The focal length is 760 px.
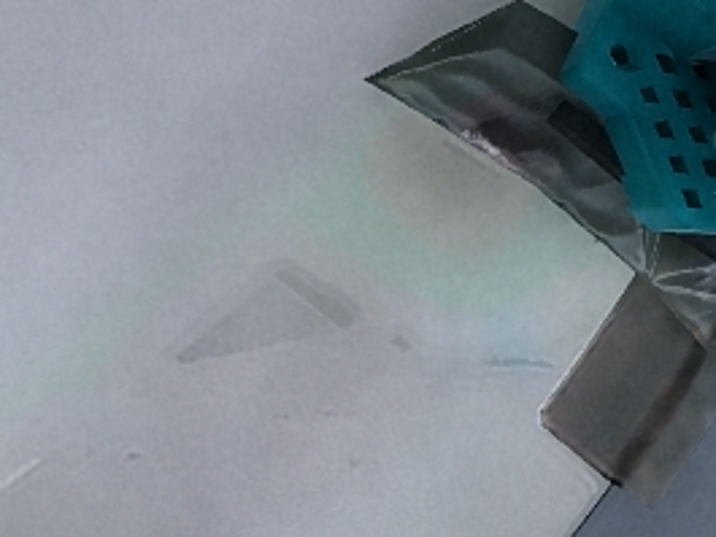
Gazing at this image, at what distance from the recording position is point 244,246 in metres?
0.175

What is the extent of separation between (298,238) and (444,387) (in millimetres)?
52

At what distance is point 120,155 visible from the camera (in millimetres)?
167

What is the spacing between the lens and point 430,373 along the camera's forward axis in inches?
7.38

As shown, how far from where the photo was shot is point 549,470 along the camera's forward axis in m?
0.197

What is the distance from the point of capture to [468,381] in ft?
0.623

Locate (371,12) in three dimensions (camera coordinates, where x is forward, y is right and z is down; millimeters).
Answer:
(182, 5, -63)

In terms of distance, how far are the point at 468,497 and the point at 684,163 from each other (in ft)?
0.320

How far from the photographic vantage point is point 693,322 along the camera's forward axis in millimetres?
204

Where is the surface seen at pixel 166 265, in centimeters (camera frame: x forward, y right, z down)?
(17.0, -4.4, 0.0)

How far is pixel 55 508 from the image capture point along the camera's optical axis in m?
0.165

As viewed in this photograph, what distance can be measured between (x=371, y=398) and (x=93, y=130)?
0.092m

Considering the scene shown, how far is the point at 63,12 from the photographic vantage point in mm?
162

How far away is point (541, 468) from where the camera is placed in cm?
19.6

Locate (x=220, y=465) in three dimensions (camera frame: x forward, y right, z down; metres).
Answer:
(0.175, -0.031, 0.047)
